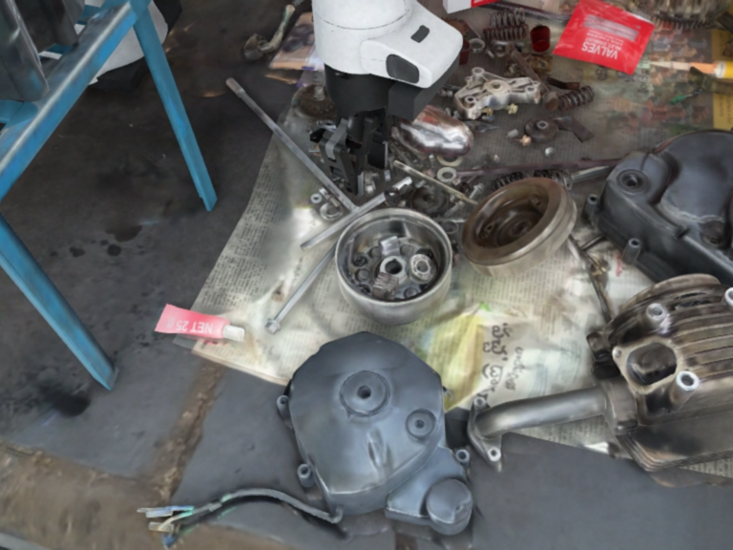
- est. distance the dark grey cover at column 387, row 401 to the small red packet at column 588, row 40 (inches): 22
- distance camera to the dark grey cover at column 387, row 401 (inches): 24
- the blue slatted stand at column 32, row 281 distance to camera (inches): 21
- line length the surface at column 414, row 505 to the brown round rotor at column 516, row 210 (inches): 12
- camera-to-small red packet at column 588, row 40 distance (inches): 35
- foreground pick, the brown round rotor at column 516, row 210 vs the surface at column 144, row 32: surface at column 144, row 32
